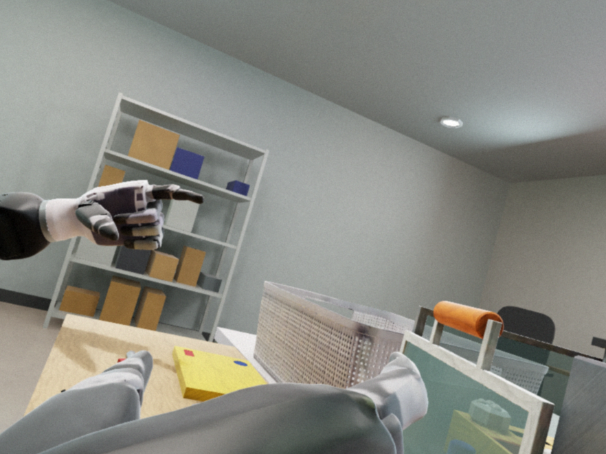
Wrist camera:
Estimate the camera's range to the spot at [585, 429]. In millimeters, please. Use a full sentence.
In this image, the depth of the spot at [585, 429] is roughly 183 millimeters.
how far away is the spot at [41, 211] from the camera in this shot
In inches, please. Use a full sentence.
The spot at [41, 211] is at a depth of 20.3 inches.
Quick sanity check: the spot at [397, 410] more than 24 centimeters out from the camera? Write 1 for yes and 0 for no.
0
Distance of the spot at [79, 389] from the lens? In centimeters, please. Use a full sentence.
Looking through the camera, the spot at [79, 389] is about 13.1 centimeters away.
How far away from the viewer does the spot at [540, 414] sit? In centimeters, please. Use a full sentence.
The spot at [540, 414] has a depth from the camera of 20.1 centimeters.
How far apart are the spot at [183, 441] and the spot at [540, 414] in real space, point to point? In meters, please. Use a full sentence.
distance from the spot at [183, 441] to the spot at [540, 414] is roughly 0.186 meters
